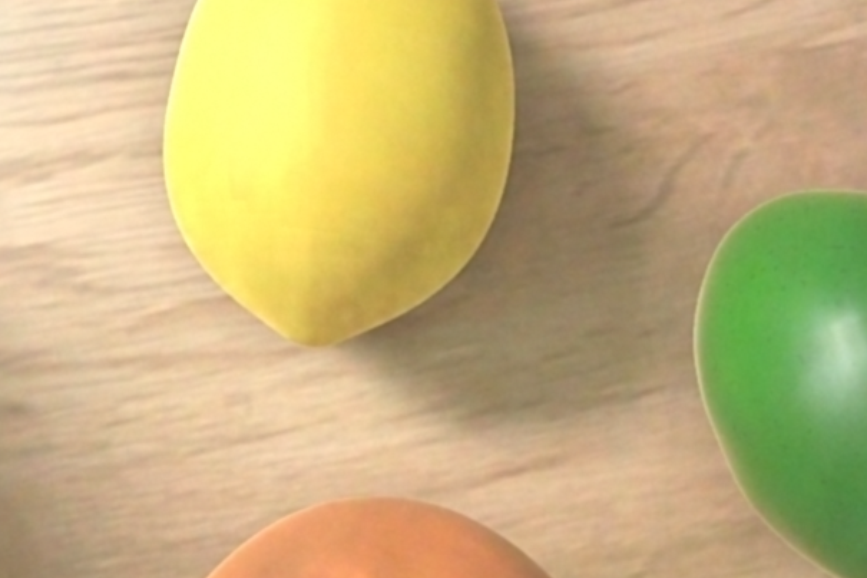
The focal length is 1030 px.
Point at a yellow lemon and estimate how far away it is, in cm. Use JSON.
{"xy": [327, 151], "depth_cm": 17.0}
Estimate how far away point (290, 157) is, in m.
0.17
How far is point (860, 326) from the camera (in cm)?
16.9
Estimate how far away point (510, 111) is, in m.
0.19
